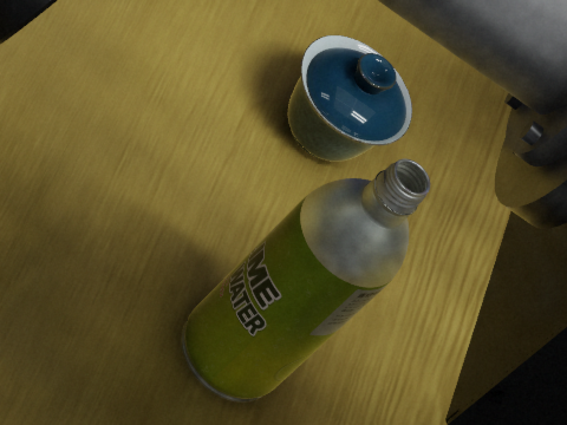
Which lies at a shorter distance from the camera: the spot at <551, 361> or the spot at <402, 119>?
Answer: The spot at <551, 361>.
the spot at <63, 92> further than 3 ft from cam
(Y/N)
Answer: Y.
Along the viewing direction, how far away is the drink bottle at pixel <281, 325>? (Unit: feet)
Answer: 4.5 ft.
From the camera, how far is the teacup bowl at pixel <310, 138>? (Unit: feet)
Answer: 5.1 ft.
Distance of the teacup bowl at pixel <310, 138> relative to the drink bottle at pixel <281, 325>? (Unit: feet)
Answer: 0.7 ft.
In this picture, how far from the camera is the spot at <438, 98>? (Unit: feet)
Answer: 5.5 ft.
